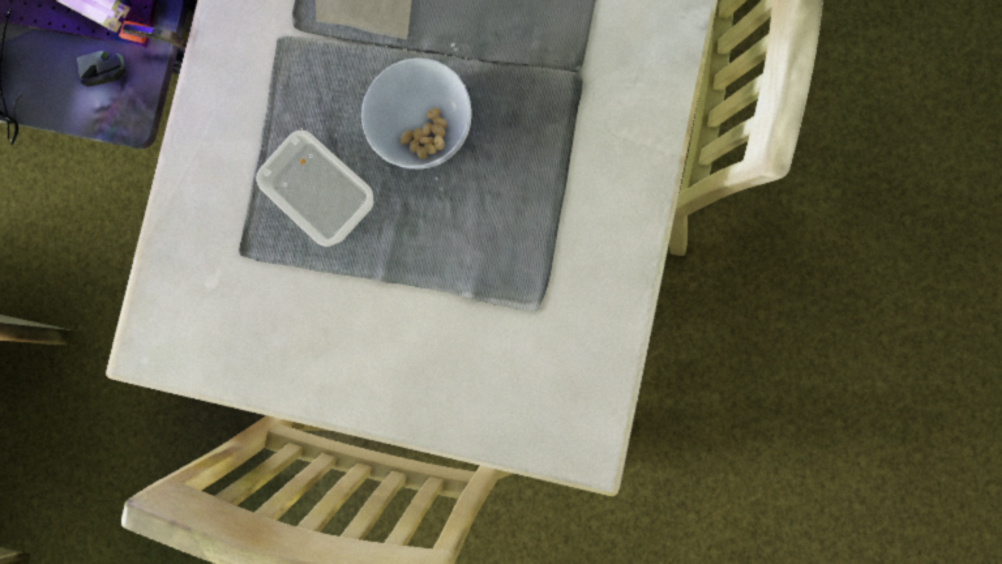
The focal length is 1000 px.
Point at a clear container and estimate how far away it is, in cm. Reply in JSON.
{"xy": [298, 182], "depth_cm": 142.3}
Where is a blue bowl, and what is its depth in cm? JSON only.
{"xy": [384, 122], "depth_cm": 138.9}
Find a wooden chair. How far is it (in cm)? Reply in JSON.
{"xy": [778, 115], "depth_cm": 121.1}
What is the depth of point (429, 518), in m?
2.10
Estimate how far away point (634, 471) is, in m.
2.04
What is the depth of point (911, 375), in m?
1.98
